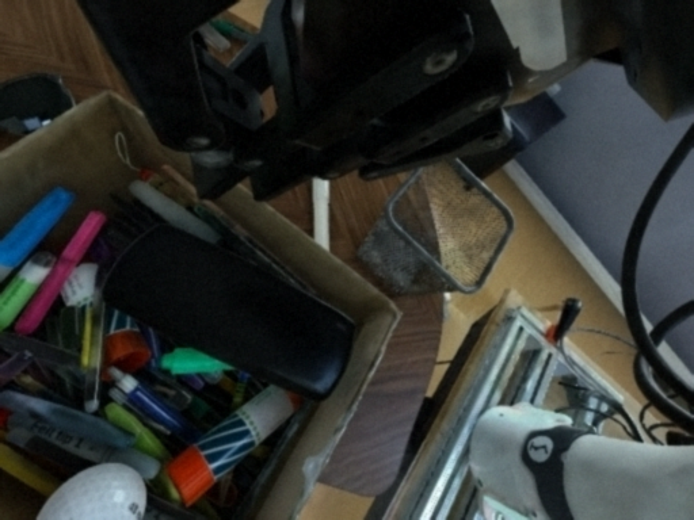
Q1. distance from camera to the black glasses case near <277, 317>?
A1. Around 7 in.

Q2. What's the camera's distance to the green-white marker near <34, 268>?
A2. Around 7 in.

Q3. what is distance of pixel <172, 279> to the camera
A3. Around 7 in.

